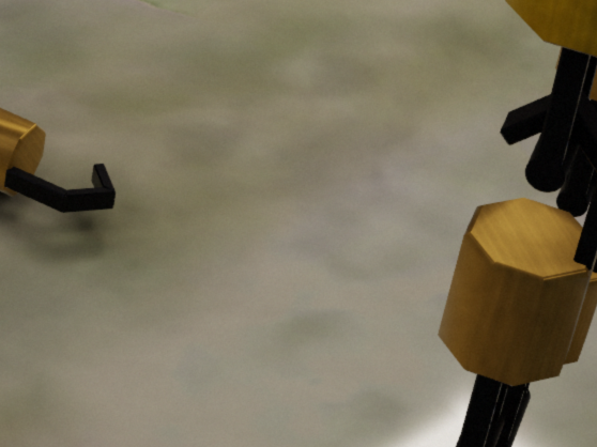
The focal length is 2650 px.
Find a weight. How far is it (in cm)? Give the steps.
Location: (510, 265)
Edge pixels: (458, 256), (585, 294)
Size in the image = √((585 - 458)² + (294 - 256)²) = 133 px
True size ≈ 2.0 cm
Depth = focal length × true size / size in the image = 2650 × 2.0 / 133 = 39.8 cm
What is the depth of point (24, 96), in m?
0.755
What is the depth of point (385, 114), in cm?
77.9
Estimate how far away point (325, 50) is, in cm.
80.0
